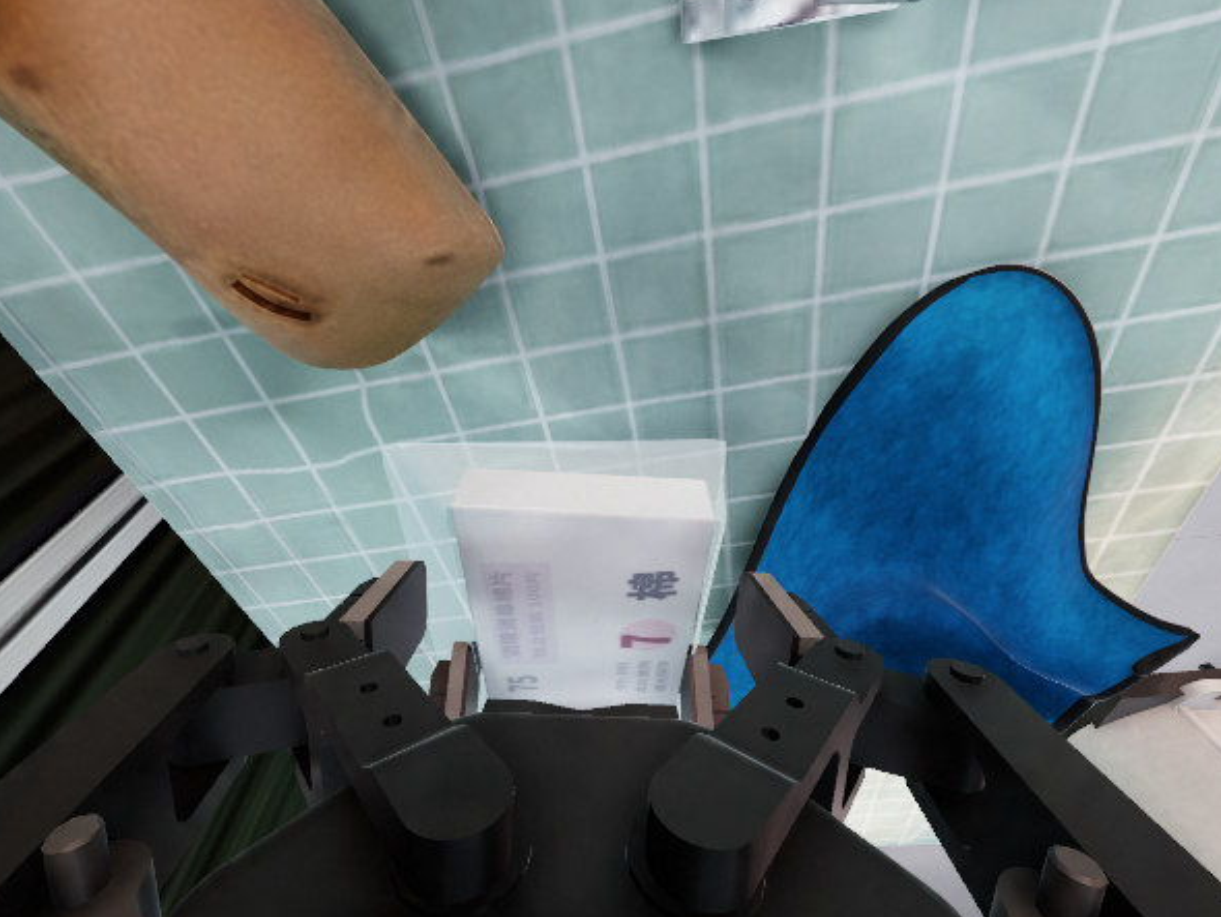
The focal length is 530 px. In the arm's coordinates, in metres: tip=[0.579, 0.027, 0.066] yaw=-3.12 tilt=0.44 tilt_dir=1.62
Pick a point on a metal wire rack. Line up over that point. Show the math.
Metal wire rack: pixel (739, 7)
Where the gripper would land: (582, 569)
Error right in the image ≈ 0.042 m
Error up in the image ≈ 0.135 m
Image right, in the arm's axes = (cos(yaw), sin(yaw)) = (cos(-3.12), sin(-3.12)) = (-1.000, -0.022)
Image up, in the arm's axes = (-sin(yaw), cos(yaw)) = (0.022, -1.000)
Move = error right × image right + error up × image up = 0.042 × (-1.000, -0.022) + 0.135 × (0.022, -1.000) = (-0.039, -0.136) m
Target = tip + move = (0.579, 0.027) + (-0.039, -0.136) = (0.540, -0.109) m
Distance to move = √((-0.039)² + (-0.136)²) = 0.141 m
Lined up before the move (within 0.02 m)? 0.141 ≥ 0.02, so no
